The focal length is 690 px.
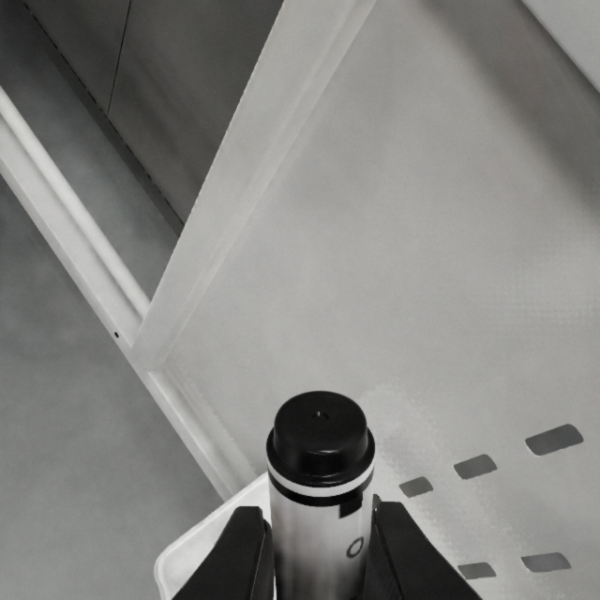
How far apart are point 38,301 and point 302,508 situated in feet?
2.60

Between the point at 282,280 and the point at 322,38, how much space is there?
0.12 m

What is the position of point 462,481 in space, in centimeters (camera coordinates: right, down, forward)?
(6.0, 6.7, 25.6)

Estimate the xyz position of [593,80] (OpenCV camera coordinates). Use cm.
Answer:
(5.9, -4.4, 13.9)

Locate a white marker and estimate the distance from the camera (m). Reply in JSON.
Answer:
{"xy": [307, 444], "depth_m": 0.090}

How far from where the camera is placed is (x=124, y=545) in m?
0.75

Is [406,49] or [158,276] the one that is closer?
[406,49]

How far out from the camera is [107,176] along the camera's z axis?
0.92 m

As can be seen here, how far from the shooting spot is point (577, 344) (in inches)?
7.37

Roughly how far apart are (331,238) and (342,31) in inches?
3.09

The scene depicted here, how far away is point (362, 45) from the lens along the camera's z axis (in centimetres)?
19.5

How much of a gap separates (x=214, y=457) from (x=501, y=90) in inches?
12.49

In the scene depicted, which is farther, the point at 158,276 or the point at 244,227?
the point at 158,276

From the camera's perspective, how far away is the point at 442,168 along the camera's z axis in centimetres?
19.4

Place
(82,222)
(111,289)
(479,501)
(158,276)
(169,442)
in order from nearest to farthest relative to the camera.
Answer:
(479,501), (82,222), (111,289), (169,442), (158,276)

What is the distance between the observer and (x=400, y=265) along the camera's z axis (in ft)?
0.74

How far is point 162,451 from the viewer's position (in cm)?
80.6

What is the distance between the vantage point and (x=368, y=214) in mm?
226
